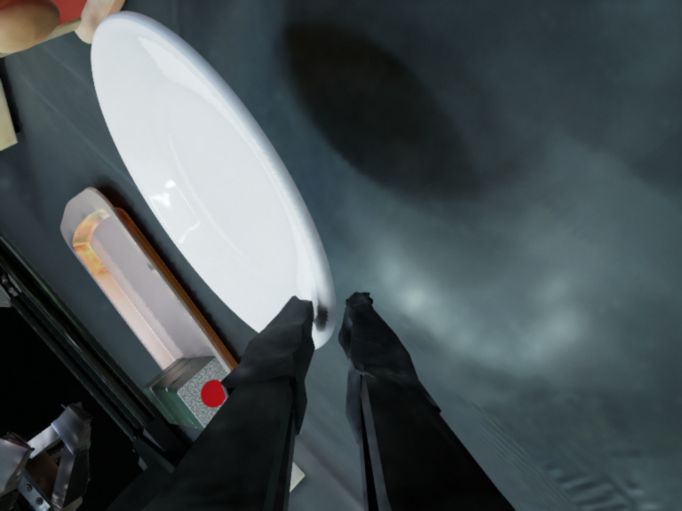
[request] Tell me which of the white plate seen at (x=205, y=135) and the green sushi slice seen at (x=170, y=401) sits nearer to the lens. Answer in a sentence.
[reply] The white plate is nearer the lens.
[request] Calculate the distance from the white plate seen at (x=205, y=135) to the green sushi slice seen at (x=170, y=401). Tell me briefly.
[reply] approx 31.0 centimetres
[request] what depth is the tray seen at (x=97, y=242) at
Answer in a sentence.
[reply] It's 45.1 centimetres away.
